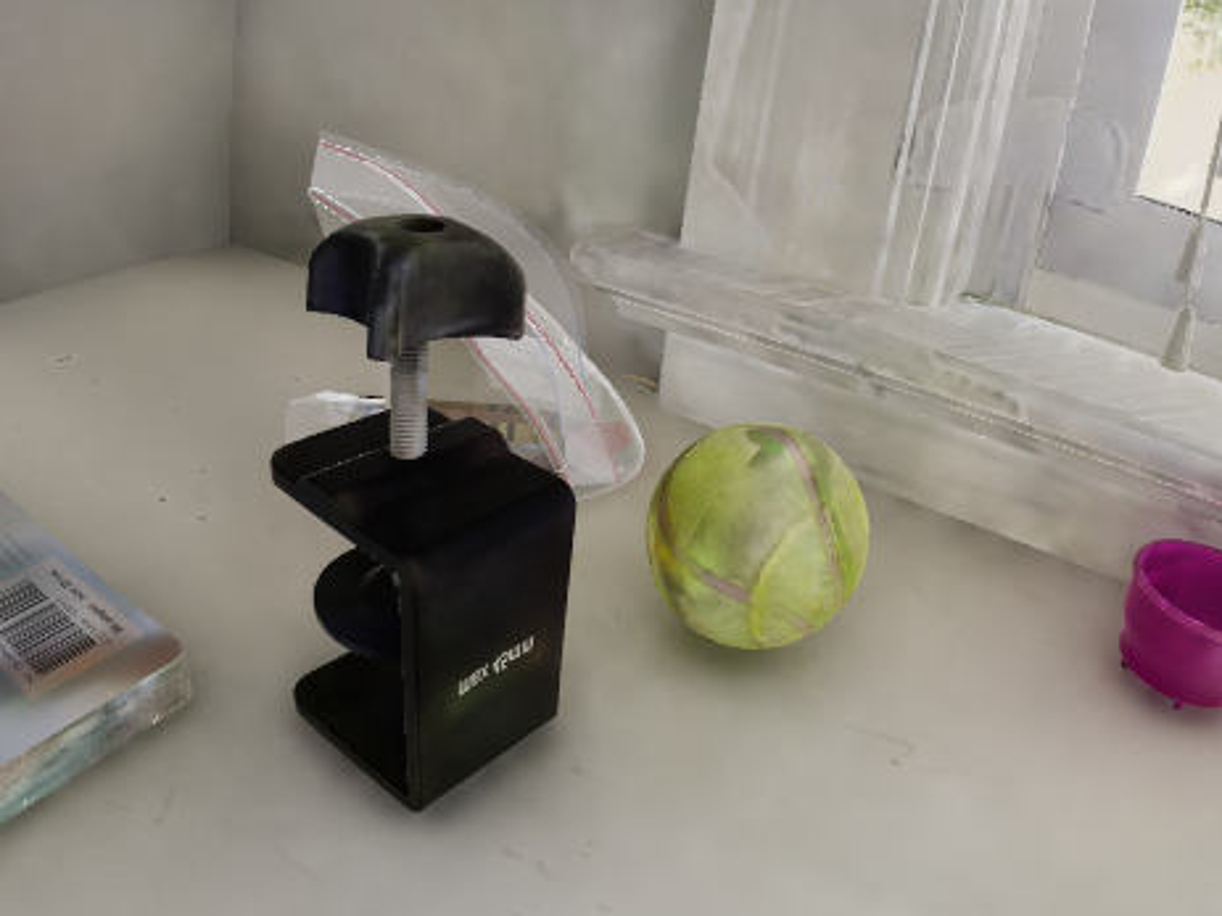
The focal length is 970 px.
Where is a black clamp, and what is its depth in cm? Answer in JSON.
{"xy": [442, 653], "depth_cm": 18.3}
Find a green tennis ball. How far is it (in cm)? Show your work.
Location: (713, 534)
Edges: (756, 422), (756, 648)
Apparent size = 648 − 422 = 226 px
Physical size ≈ 6.1 cm
Depth = focal length × physical size ÷ apparent size = 970 × 6.1 ÷ 226 = 26.2 cm
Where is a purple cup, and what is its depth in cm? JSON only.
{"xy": [1220, 640], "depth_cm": 25.0}
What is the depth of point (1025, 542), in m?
0.356
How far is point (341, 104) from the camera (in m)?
0.465
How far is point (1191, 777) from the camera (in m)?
0.246
